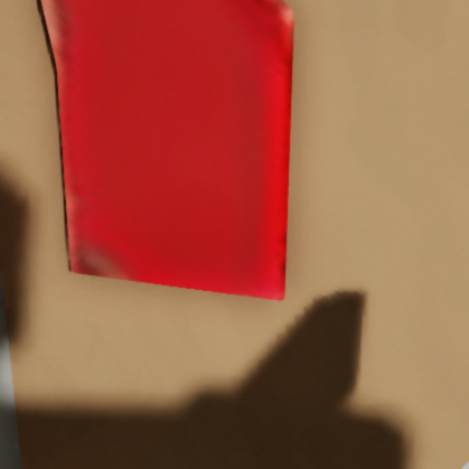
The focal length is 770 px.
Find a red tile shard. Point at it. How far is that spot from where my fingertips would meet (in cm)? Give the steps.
Where the fingertips would meet: pixel (198, 366), depth ≈ 7.5 cm
Red tile shard: pixel (208, 209), depth ≈ 11.3 cm
Ahead = object depth − fingertip depth = 11.3 − 7.5 = 3.8 cm
Right of the fingertips ≈ -0.2 cm
Down from the fingertips ≈ -2.0 cm
Distance = √(ahead² + right² + down²) = √(3.8² + (-0.2)² + (-2.0)²) = 4.3 cm
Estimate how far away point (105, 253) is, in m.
0.115
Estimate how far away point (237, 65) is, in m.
0.106
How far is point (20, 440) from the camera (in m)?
0.132
